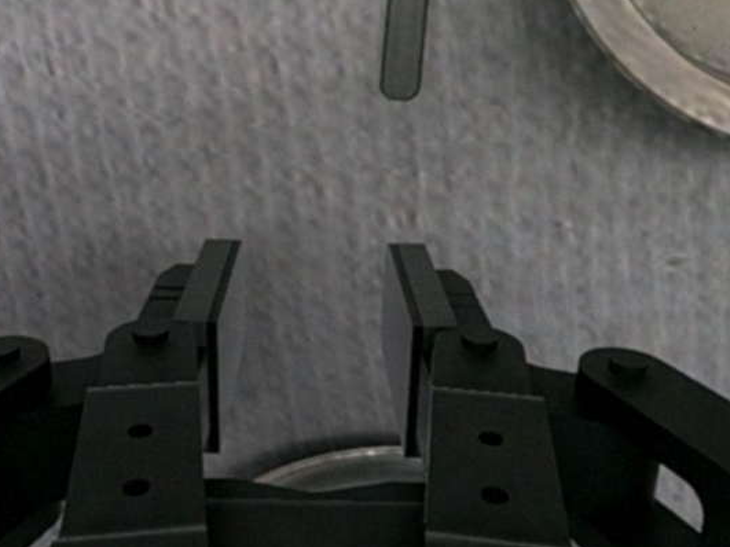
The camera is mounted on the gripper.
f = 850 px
[request] Nearer to camera: the spot at pixel (711,351), or the spot at pixel (594,381)? Answer in JSON.
[reply] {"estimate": "spot at pixel (594,381)"}
[request] Say how far the spot at pixel (455,4) is from the spot at pixel (171,303). In inches, please. Answer in JSON.
[reply] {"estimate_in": 4.3}
[request] how far between the spot at pixel (594,381) and the spot at pixel (562,536)
In inches, please. Answer in JSON.
[reply] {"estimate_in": 1.5}
[request] What distance separates the spot at pixel (711,351) from the spot at pixel (231,276) in inches? Answer in JSON.
[reply] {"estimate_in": 6.1}
[request] The spot at pixel (562,536) is it farther from camera than the spot at pixel (171,303)? Answer in JSON.
[reply] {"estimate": false}
[request] Estimate the camera's range to the spot at pixel (455,4). In inches, please. Answer in JSON.
[reply] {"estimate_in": 7.9}
[request] Which is further into the scene, the spot at pixel (79,116) or the spot at pixel (231,276)? Answer in JSON.
[reply] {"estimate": "spot at pixel (79,116)"}
